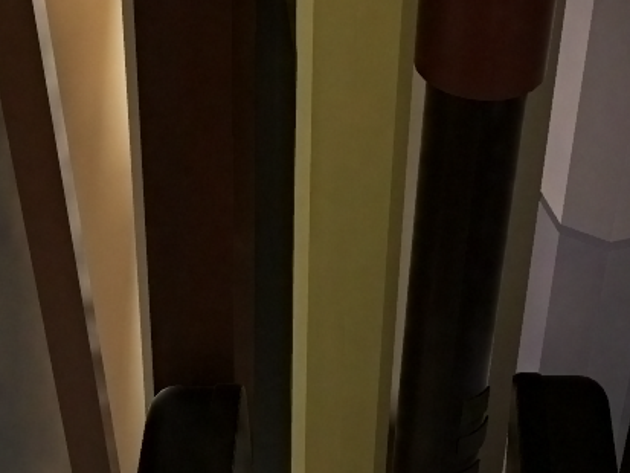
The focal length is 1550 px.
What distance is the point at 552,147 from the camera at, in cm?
10.4
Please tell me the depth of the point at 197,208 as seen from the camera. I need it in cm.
10.2
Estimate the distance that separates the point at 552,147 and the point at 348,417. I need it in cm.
2.9
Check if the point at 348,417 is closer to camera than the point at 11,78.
no
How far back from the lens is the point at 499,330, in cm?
12.4
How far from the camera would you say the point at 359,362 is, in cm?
11.7
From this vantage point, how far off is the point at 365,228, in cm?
10.9
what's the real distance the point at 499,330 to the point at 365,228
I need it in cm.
2.1
